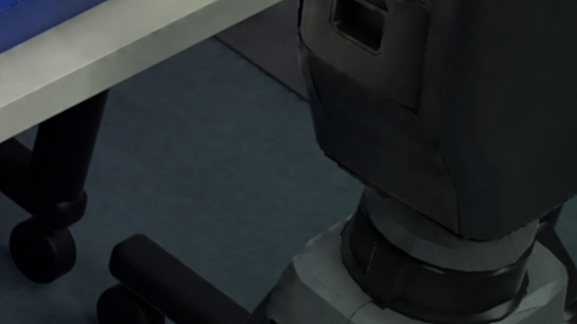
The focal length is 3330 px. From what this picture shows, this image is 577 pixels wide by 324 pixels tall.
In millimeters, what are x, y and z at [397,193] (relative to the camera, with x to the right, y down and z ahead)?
(51, 15, 1555)

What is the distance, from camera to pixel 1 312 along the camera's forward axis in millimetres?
2713

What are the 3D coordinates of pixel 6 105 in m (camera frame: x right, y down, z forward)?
(-0.135, -0.027, 1.595)

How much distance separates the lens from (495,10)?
1.439 meters

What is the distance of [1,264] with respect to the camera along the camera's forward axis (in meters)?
2.759

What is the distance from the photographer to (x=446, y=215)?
1535 millimetres

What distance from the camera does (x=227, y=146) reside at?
2.945 metres

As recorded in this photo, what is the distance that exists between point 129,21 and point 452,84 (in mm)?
256

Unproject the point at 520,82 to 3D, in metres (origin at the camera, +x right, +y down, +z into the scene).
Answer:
(0.102, -0.035, 1.476)

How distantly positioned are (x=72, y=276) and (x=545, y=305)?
45.85 inches

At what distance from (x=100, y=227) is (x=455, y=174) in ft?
4.401

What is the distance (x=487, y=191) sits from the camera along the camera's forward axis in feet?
4.965

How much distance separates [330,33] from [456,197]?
0.096 metres

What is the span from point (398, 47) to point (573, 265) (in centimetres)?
33.3

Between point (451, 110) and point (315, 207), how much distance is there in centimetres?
143.7

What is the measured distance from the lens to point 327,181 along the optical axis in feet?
9.636

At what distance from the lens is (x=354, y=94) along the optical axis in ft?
4.959

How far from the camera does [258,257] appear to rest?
2836 mm
